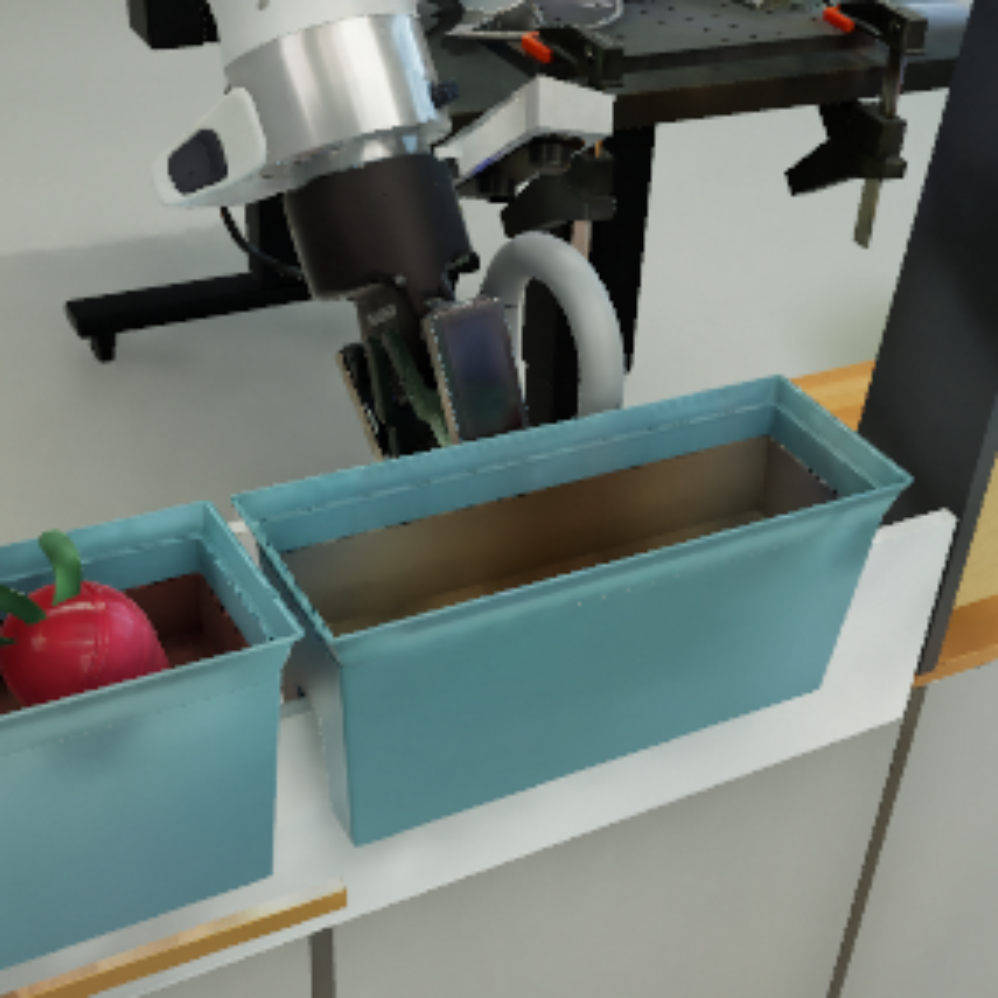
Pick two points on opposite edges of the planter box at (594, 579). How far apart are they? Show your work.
Physical span ≈ 14.5 cm
Edge pixels: (555, 424), (639, 752)
Span in pixels = √((639 - 555)² + (752 - 424)²) = 339 px
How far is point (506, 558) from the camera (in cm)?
65.9
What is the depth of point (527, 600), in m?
0.563
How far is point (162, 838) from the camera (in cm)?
54.7
